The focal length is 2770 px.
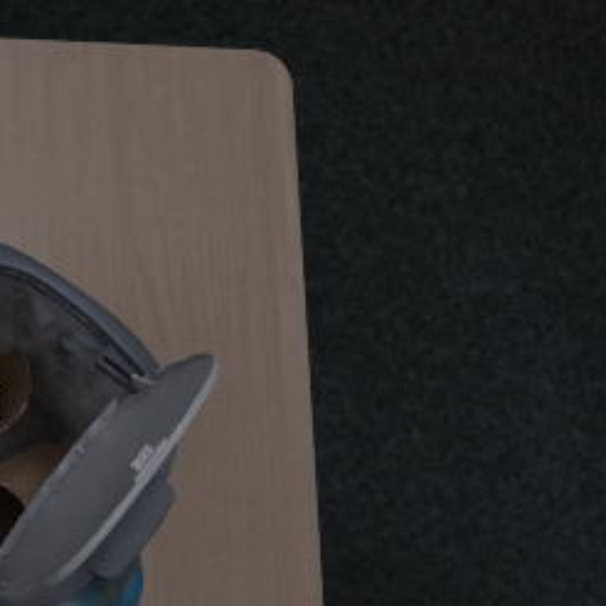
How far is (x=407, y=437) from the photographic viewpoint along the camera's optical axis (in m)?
2.576

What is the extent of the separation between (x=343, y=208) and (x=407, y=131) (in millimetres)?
104

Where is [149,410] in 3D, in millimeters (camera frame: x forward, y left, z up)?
(1535, 85, -59)

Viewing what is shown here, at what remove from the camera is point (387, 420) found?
257.5 centimetres

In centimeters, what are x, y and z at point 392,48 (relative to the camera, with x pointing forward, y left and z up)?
(267.6, -8.6, 24.4)

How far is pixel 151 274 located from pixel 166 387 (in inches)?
12.99

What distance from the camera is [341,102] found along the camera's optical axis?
8.681ft

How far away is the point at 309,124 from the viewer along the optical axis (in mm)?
2630

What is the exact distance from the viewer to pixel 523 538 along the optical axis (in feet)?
8.473

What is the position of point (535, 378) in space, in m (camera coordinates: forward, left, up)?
(2.629, -0.220, -0.071)

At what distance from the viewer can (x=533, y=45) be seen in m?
2.720

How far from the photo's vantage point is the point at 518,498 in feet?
8.502

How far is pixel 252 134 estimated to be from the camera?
1.910 meters

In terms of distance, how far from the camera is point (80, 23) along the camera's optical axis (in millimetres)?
2591
